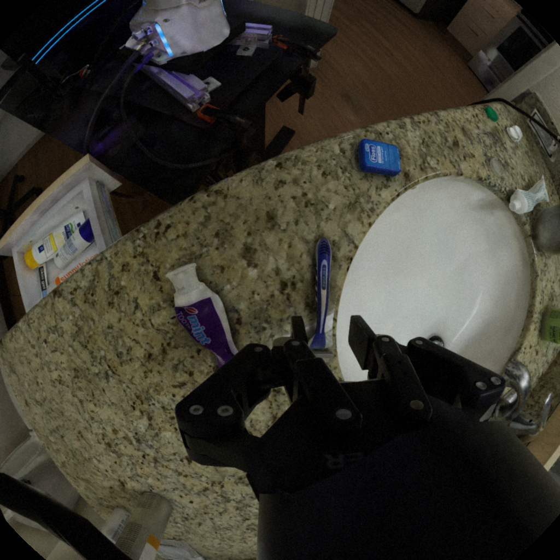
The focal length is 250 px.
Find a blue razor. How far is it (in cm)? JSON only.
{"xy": [324, 279], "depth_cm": 24.3}
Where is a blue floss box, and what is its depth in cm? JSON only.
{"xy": [382, 152], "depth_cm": 24.8}
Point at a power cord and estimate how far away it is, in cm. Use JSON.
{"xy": [485, 101], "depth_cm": 32.5}
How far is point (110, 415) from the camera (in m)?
0.242
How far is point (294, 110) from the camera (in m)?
1.100
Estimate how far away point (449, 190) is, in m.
0.338
